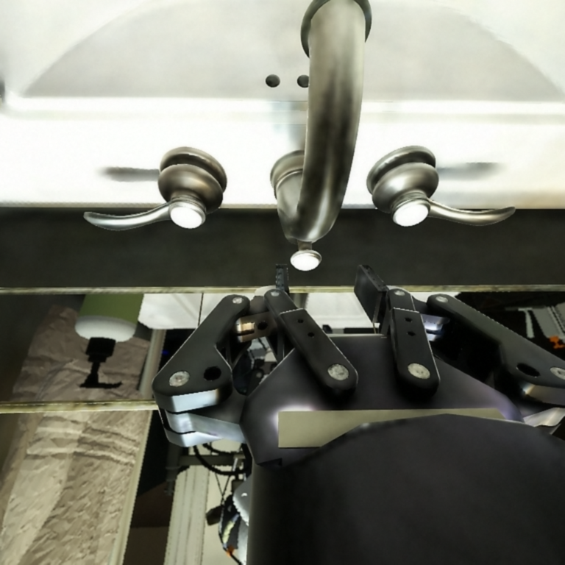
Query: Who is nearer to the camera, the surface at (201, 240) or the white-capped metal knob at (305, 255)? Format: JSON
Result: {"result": "white-capped metal knob at (305, 255)"}
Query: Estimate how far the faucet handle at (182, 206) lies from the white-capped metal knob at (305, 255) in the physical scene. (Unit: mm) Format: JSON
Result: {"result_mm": 115}
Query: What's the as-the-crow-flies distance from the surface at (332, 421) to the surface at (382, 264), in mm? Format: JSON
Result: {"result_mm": 230}
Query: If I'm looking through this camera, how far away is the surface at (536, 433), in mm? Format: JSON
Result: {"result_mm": 40}
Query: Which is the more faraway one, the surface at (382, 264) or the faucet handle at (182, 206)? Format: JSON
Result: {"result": "surface at (382, 264)"}
